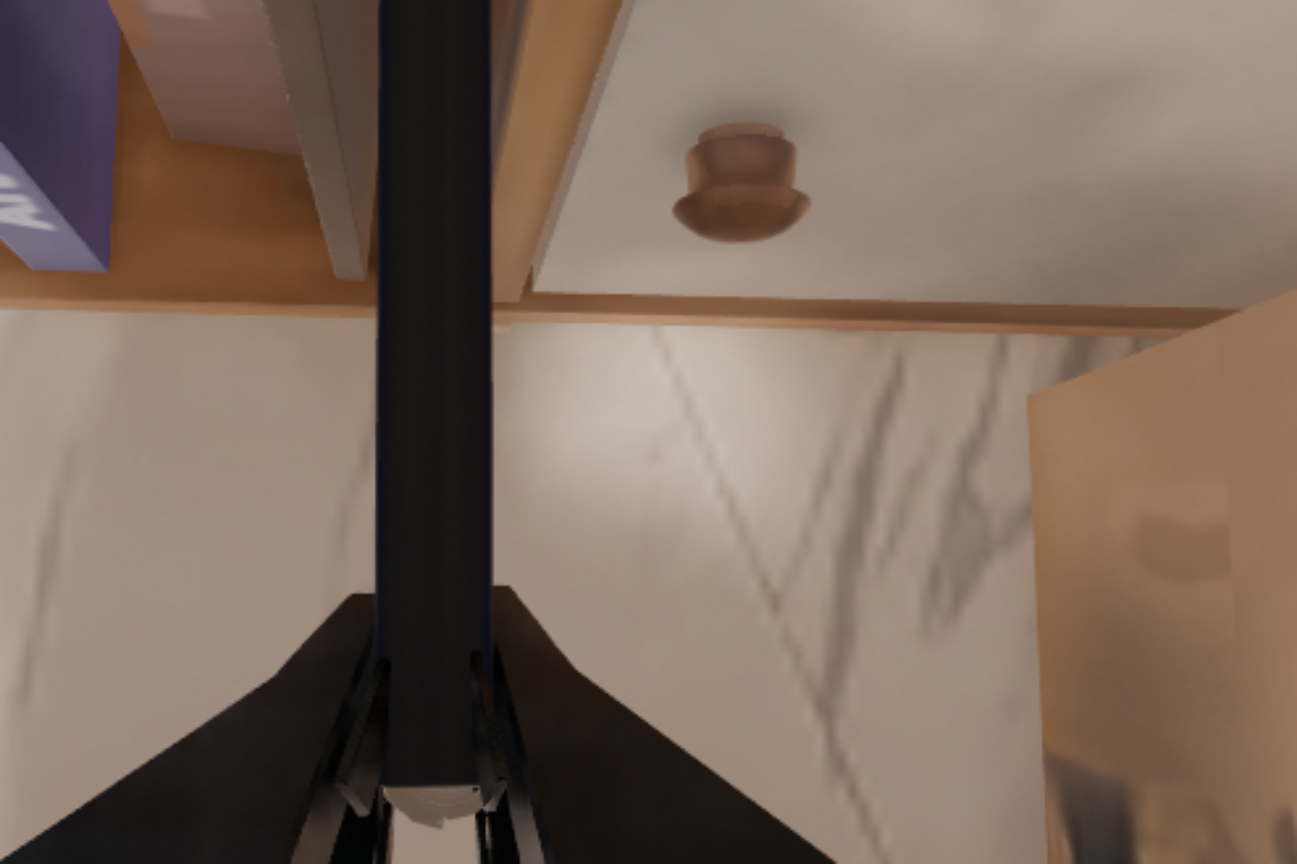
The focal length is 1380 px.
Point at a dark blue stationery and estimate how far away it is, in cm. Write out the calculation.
Location: (437, 747)
Edges: (376, 404), (492, 404)
Size in pixels = 492 - 376 = 116 px
Actual size ≈ 1.2 cm
Depth = focal length * actual size / size in pixels = 1380 * 1.2 / 116 = 14.3 cm
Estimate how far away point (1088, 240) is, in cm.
33.1
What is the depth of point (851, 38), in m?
0.223
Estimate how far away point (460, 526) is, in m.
0.139
